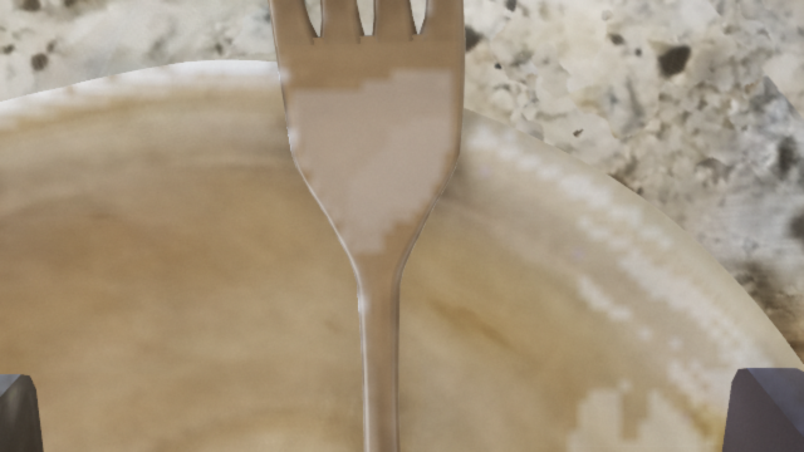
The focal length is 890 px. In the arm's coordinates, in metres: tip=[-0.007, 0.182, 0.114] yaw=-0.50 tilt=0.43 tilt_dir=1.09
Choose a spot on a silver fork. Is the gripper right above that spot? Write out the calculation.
Silver fork: at (374, 128)
Going straight down, the gripper lands at: (390, 410)
Gap right in the picture ≈ -0.002 m
Gap up in the picture ≈ 0.038 m
Picture right, in the arm's axes = (cos(yaw), sin(yaw)) = (cos(-0.50), sin(-0.50)) = (0.878, -0.479)
Picture up, in the arm's axes = (-sin(yaw), cos(yaw)) = (0.479, 0.878)
Move = gap right × picture right + gap up × picture up = -0.002 × (0.878, -0.479) + 0.038 × (0.479, 0.878) = (0.016, 0.034) m
Target = tip + move = (-0.007, 0.182) + (0.016, 0.034) = (0.009, 0.216) m
Length of the move = √(0.016² + 0.034²) = 0.038 m
Lined up (within 0.02 m)? 0.038 ≥ 0.02, so no
